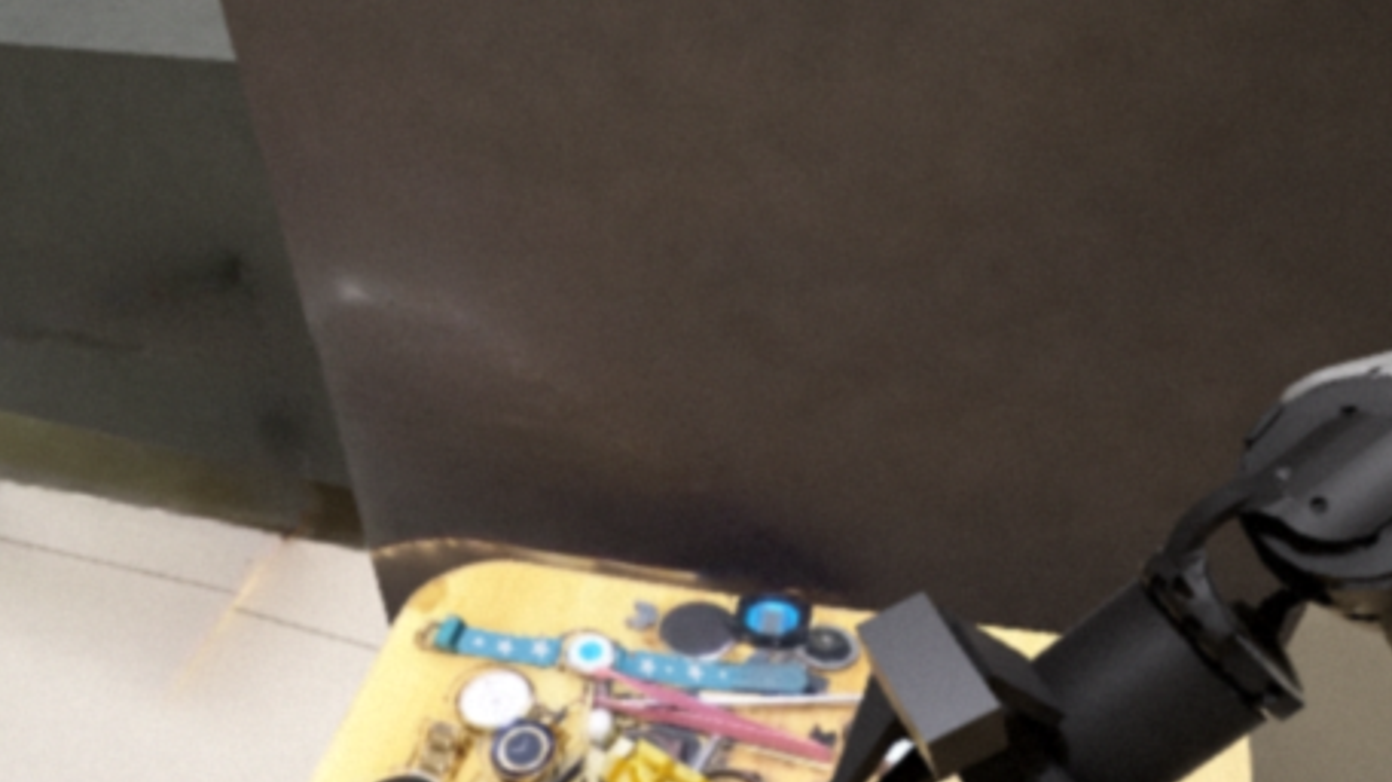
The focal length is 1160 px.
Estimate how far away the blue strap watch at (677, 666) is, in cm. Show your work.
Actual size ≈ 13.0 cm
Edges: (565, 655), (808, 680)
Size in pixels = sqrt((808 - 565)^2 + (680 - 655)^2) = 244 px
Distance = focal length * actual size / size in pixels = 1160 * 13.0 / 244 = 61.8 cm
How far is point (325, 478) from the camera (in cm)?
102.0
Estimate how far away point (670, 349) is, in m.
0.652
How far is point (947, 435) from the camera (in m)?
0.637
